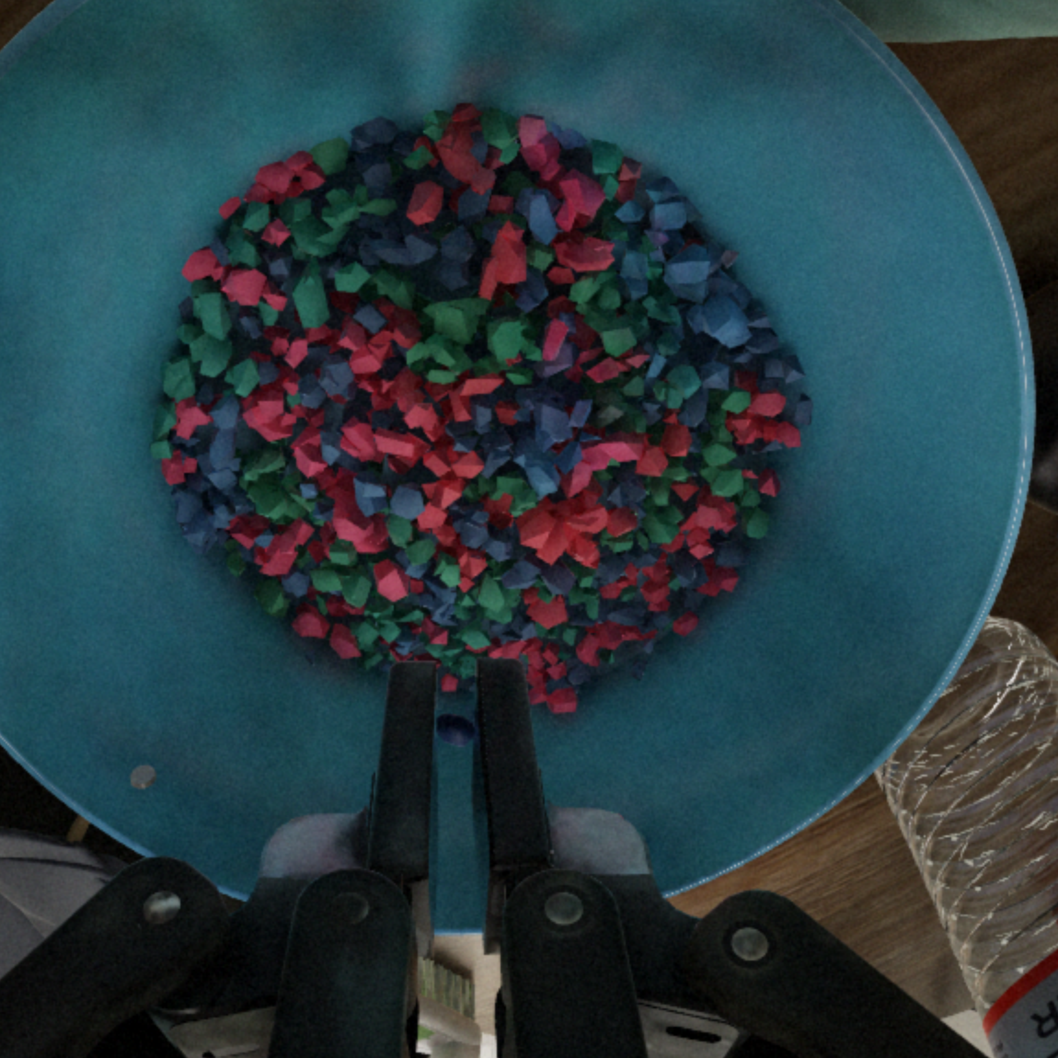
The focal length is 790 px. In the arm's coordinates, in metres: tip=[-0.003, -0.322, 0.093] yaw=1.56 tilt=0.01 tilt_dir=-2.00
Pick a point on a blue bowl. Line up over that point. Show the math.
Blue bowl: pixel (900, 304)
Where the gripper would land: (456, 541)
Error right in the image ≈ 0.064 m
Error up in the image ≈ 0.060 m
Image right, in the arm's axes = (cos(yaw), sin(yaw)) = (cos(1.56), sin(1.56)) = (0.011, 1.000)
Image up, in the arm's axes = (-sin(yaw), cos(yaw)) = (-1.000, 0.011)
Move = error right · image right + error up · image up = 0.064 · (0.011, 1.000) + 0.060 · (-1.000, 0.011) = (-0.059, 0.065) m
New position = tip + move = (-0.003, -0.322) + (-0.059, 0.065) = (-0.062, -0.257) m
Length of the move = √((-0.059)² + 0.065²) = 0.088 m
Lined up to begin with (within 0.02 m)? 0.088 ≥ 0.02, so no
